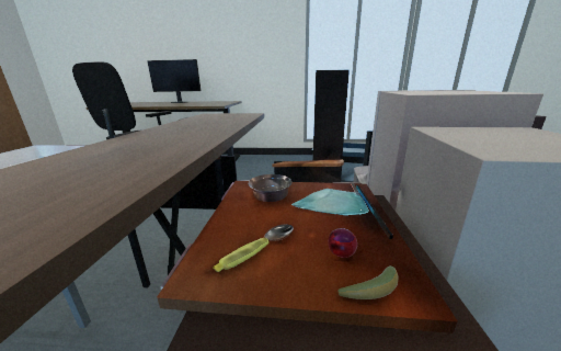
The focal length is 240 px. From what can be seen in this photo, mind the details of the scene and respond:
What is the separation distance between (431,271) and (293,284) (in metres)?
0.21

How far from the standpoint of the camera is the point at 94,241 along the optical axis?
13.4 cm

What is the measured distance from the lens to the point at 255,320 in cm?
28.2

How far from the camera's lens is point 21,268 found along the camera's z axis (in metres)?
0.11

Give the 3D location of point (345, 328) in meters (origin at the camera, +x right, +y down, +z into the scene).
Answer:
(0.075, 0.176, 0.271)

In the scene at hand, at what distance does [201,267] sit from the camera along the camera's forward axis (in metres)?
0.34

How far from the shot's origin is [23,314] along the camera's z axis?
10.0cm

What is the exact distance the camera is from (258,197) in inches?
20.75

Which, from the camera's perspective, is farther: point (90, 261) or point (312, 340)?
point (312, 340)

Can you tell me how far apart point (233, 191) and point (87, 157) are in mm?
329

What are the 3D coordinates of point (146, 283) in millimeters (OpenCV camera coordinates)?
(-657, 528, 1157)

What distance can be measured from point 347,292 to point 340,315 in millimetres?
27

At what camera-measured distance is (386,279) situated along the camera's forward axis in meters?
0.29

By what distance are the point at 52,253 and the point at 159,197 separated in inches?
3.26

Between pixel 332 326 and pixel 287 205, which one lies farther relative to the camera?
pixel 287 205

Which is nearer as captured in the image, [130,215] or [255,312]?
[130,215]

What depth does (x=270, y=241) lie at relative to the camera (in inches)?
15.46
